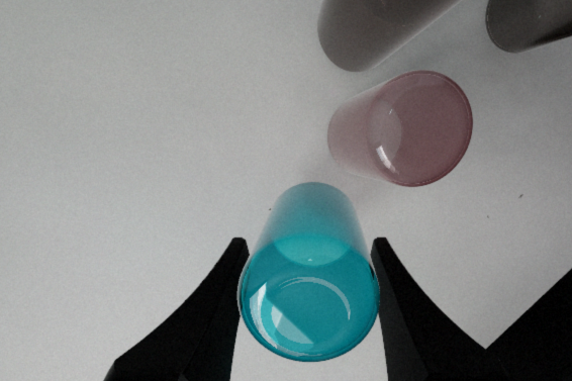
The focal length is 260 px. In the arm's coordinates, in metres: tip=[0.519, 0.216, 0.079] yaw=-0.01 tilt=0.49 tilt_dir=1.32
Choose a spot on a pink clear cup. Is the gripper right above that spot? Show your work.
Pink clear cup: pixel (393, 147)
Where the gripper would land: (296, 203)
Gap right in the picture ≈ 0.044 m
Gap up in the picture ≈ 0.052 m
Picture right, in the arm's axes = (cos(yaw), sin(yaw)) = (cos(-0.01), sin(-0.01)) = (1.000, -0.010)
Picture up, in the arm's axes = (-sin(yaw), cos(yaw)) = (0.010, 1.000)
Move = gap right × picture right + gap up × picture up = 0.044 × (1.000, -0.010) + 0.052 × (0.010, 1.000) = (0.045, 0.052) m
New position = tip + move = (0.519, 0.216) + (0.045, 0.052) = (0.564, 0.268) m
Length of the move = √(0.045² + 0.052²) = 0.069 m
Lined up (within 0.02 m)? 0.069 ≥ 0.02, so no
